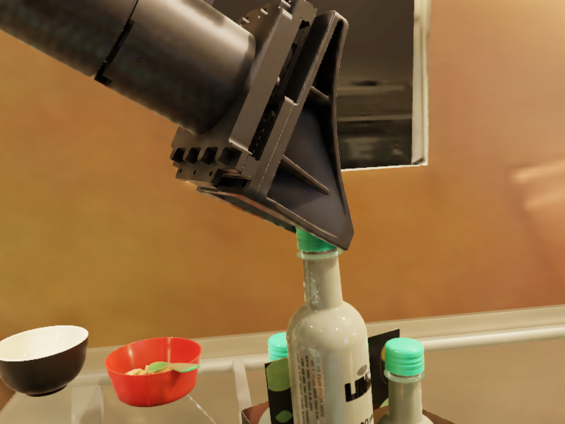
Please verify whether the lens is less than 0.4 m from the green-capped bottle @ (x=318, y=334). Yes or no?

yes

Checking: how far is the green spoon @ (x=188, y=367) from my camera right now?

about 0.576 m

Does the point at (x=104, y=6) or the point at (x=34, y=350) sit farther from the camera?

the point at (x=34, y=350)

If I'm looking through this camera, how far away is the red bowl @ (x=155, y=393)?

about 0.608 m

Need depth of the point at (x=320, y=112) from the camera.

about 0.269 m

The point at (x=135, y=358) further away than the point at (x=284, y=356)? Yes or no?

yes

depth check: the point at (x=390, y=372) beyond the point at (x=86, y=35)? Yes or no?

yes

